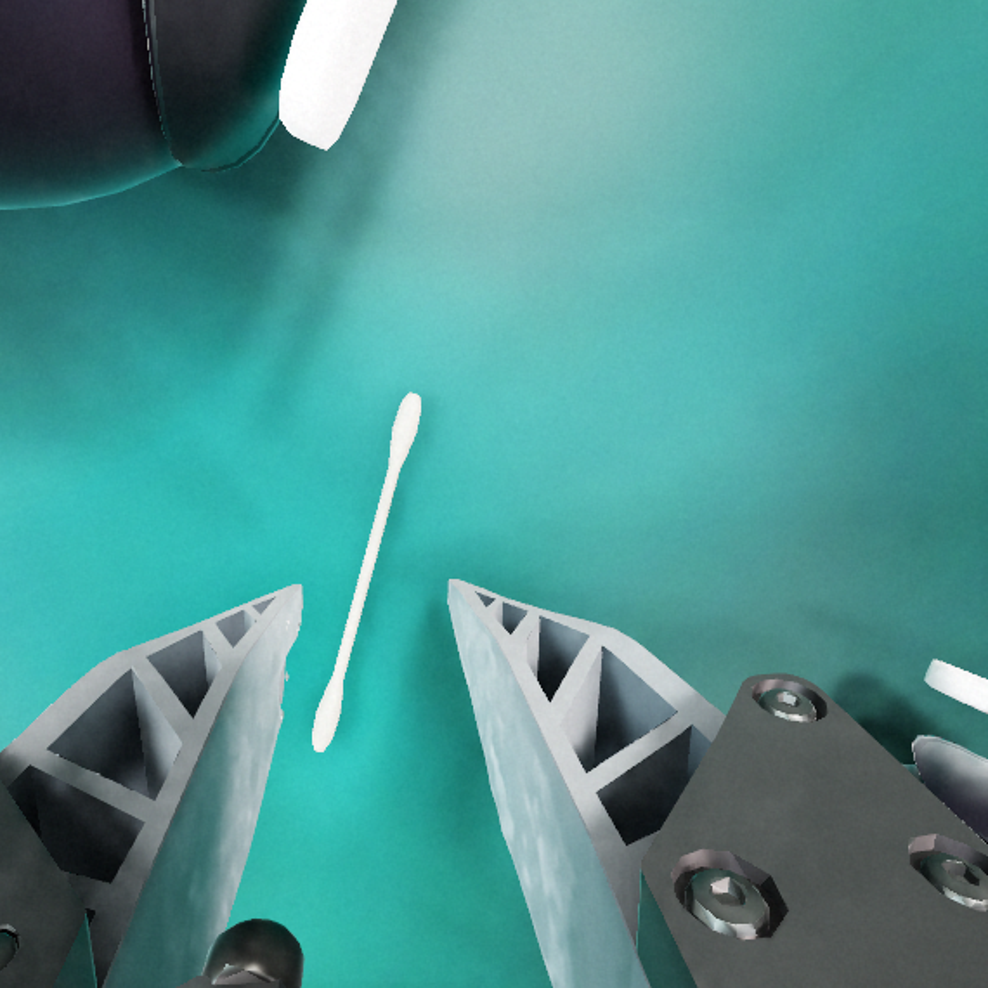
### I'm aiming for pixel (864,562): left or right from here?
right

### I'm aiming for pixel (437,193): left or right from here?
right

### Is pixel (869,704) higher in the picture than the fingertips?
no

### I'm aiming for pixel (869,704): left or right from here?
right

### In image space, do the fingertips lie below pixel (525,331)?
yes

